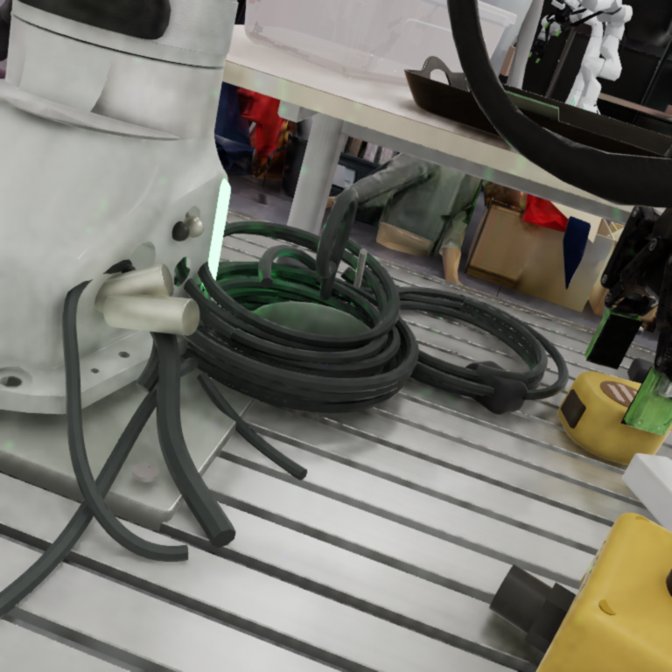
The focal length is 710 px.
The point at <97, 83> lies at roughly 33.8 centimetres from the camera.
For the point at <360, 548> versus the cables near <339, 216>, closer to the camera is the point at <360, 548>.
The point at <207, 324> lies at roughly 39.2 centimetres from the camera.
